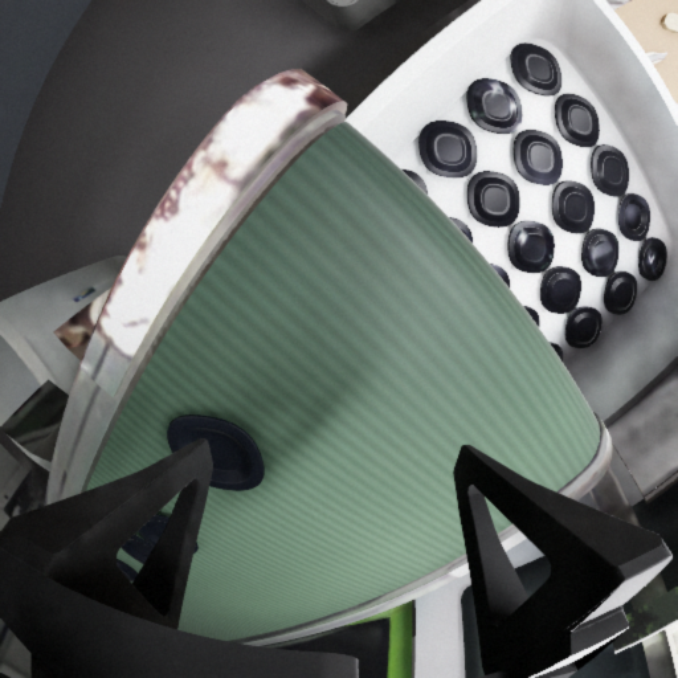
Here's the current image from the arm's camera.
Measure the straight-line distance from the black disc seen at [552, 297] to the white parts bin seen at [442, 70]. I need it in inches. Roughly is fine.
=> 11 in
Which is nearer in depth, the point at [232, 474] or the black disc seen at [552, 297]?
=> the point at [232, 474]
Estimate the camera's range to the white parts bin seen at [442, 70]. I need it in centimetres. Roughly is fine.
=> 21 cm
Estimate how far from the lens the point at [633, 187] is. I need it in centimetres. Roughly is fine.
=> 28 cm
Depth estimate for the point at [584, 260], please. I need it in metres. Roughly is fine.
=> 0.33 m
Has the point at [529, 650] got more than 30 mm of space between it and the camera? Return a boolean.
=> true
